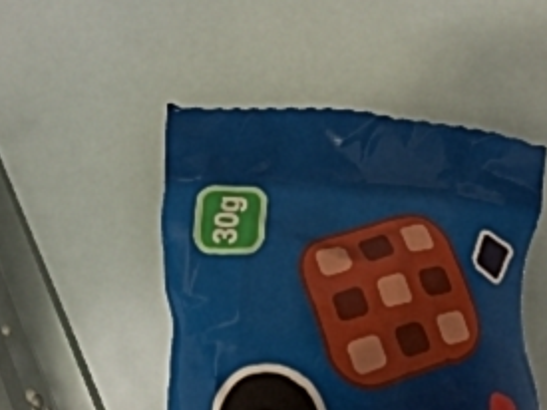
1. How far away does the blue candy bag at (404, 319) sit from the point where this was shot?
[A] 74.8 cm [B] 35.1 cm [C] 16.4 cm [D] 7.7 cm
[D] 7.7 cm
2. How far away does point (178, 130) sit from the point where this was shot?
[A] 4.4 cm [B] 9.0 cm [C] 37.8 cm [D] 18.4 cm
[B] 9.0 cm
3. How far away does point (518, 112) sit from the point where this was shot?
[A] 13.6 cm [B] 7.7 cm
[A] 13.6 cm
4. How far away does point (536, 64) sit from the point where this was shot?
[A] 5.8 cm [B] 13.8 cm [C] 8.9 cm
[B] 13.8 cm
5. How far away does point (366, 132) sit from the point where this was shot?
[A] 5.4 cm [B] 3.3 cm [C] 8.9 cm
[C] 8.9 cm
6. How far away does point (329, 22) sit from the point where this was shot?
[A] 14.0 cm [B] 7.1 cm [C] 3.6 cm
[A] 14.0 cm
